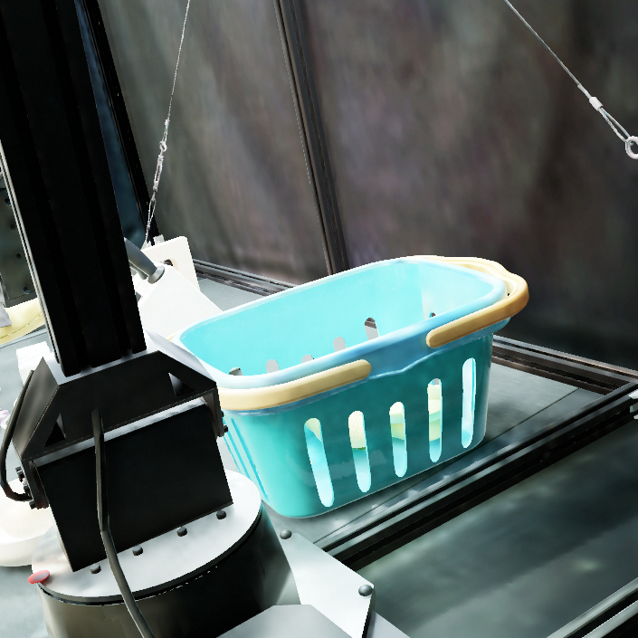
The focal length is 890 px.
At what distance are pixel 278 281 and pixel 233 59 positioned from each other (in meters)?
0.30

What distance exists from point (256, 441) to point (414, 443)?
0.12 metres

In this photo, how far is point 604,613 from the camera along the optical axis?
0.47m

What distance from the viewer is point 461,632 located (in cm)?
50.7

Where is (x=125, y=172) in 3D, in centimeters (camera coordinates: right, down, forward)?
(-33.4, -25.3, 153.9)

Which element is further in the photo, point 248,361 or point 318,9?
point 318,9

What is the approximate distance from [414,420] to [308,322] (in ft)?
0.51

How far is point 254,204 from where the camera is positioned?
1.23 metres

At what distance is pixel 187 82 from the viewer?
127.9 centimetres

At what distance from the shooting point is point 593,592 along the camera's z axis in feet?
1.70

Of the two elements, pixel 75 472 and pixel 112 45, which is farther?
pixel 112 45

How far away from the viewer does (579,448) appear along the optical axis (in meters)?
0.68

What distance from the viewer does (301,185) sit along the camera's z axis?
110.6cm

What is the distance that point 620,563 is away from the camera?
1.769 feet

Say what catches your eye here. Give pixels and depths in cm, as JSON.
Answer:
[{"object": "blue basket", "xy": [376, 379], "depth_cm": 62.1}]

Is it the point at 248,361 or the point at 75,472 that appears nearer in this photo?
the point at 75,472

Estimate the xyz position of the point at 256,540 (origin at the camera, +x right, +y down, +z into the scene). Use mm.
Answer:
(-32, 112, 447)

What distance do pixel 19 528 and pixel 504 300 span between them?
405 mm
